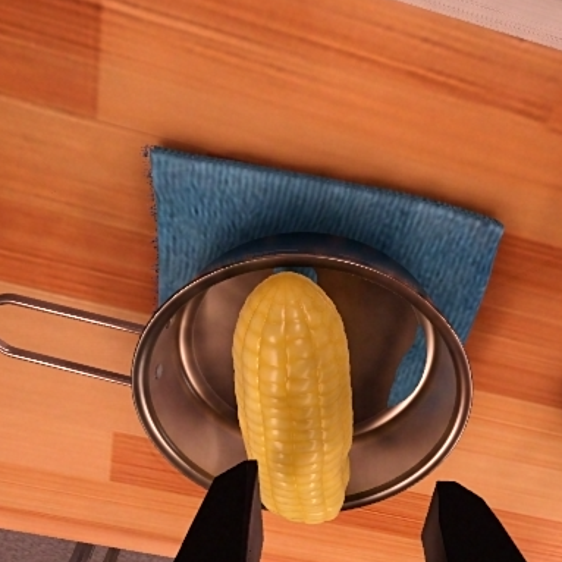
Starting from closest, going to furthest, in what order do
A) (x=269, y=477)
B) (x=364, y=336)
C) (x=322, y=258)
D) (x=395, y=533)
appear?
1. (x=322, y=258)
2. (x=269, y=477)
3. (x=364, y=336)
4. (x=395, y=533)

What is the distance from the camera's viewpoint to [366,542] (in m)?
0.232

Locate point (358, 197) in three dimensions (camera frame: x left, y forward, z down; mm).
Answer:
(-22, 143, -24)

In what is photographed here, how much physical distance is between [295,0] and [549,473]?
0.651 ft

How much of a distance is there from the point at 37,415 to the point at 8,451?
27 millimetres

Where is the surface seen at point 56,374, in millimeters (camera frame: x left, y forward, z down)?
(83, 194, 35)

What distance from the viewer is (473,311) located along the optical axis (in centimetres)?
15.8

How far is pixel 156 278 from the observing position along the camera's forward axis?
169 mm

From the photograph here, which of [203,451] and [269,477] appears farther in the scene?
[203,451]

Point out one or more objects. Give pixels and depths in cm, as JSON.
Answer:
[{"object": "yellow corn cob", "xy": [286, 325], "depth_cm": 11.9}, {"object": "metal pan", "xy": [402, 445], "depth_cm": 17.1}]

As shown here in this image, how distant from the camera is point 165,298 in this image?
0.544 feet

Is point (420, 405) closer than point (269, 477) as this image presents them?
No

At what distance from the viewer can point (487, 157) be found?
14.1 centimetres

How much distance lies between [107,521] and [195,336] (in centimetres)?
12.2

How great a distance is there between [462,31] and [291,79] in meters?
0.045

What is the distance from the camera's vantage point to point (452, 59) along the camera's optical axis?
12.9cm

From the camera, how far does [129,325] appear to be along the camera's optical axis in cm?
14.1

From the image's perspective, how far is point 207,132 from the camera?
0.144m
